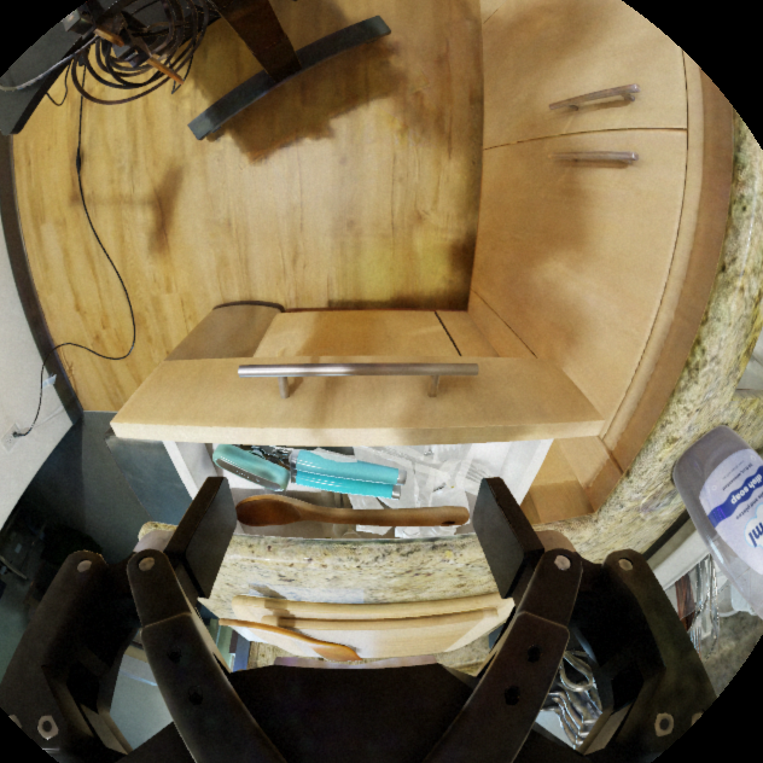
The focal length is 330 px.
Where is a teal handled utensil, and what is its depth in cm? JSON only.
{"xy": [320, 472], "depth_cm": 34.0}
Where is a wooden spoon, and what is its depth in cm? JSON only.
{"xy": [263, 510], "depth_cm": 42.4}
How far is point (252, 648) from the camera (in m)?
0.567
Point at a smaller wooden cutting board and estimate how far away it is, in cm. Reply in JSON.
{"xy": [462, 632], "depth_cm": 39.6}
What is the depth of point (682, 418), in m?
0.195
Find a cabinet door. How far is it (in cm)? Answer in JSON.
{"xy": [598, 297], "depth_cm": 35.1}
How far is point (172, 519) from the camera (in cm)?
62.4
